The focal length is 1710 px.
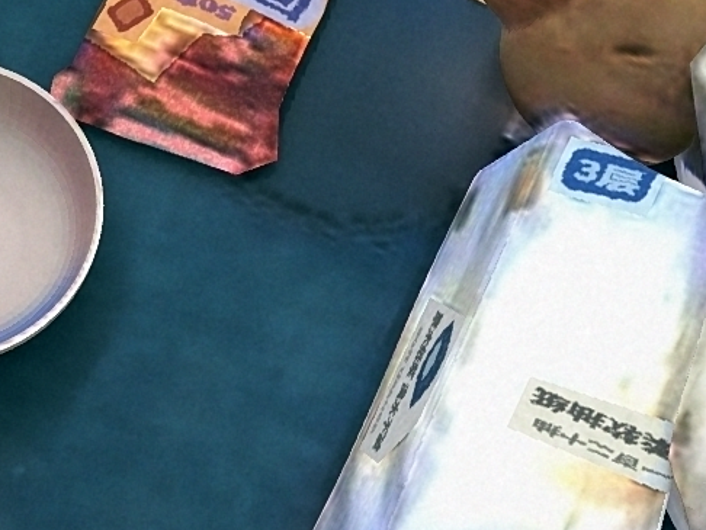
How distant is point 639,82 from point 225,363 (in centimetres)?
20.0

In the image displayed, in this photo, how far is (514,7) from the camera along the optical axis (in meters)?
0.681

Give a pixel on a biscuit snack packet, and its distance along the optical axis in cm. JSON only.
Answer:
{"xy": [243, 2], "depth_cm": 72.4}

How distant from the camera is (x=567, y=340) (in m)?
0.649

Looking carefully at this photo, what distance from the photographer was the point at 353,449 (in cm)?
68.9

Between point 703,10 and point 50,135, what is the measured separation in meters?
0.263

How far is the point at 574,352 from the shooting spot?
64.8 cm

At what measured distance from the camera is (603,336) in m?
0.651

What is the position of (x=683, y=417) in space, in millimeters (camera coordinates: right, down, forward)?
(122, 57, 639)

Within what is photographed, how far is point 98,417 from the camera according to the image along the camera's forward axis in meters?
0.687

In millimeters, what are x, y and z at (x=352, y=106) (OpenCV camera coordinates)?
(0, -68, 735)

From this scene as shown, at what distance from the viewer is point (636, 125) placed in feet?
2.207

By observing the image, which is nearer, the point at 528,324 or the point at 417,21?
the point at 528,324

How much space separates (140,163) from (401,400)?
152 mm

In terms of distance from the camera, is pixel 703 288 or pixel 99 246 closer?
pixel 703 288

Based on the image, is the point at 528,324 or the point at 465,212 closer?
the point at 528,324

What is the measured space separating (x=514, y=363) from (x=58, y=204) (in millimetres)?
197

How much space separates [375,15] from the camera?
2.454 feet
